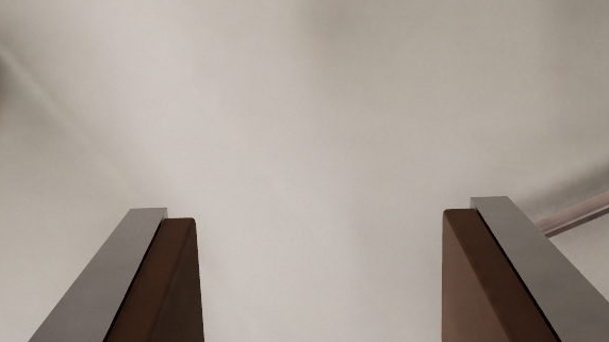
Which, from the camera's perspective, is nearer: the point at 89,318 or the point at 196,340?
the point at 89,318

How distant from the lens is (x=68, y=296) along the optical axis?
0.212ft

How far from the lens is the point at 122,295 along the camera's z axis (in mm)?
65

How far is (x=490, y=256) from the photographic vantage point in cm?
7.1

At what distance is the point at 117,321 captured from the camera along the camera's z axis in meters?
0.061

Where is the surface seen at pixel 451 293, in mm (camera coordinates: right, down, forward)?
(14, 12, 80)

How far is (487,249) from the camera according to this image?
7.2cm

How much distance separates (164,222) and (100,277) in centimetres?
1.5

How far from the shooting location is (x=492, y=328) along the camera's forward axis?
0.204 ft

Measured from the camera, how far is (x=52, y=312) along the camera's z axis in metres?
0.062

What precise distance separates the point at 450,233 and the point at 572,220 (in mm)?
51

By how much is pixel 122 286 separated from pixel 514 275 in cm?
3.1

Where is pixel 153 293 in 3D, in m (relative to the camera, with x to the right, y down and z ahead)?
(-0.012, 0.010, 0.066)

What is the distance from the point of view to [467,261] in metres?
0.071

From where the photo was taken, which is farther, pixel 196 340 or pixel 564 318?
pixel 196 340

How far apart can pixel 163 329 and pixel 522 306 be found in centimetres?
2.7

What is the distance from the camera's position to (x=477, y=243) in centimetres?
7.4

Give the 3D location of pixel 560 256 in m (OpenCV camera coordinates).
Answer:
(0.021, 0.007, 0.069)

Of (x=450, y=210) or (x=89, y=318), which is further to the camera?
(x=450, y=210)

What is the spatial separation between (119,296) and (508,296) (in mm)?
29
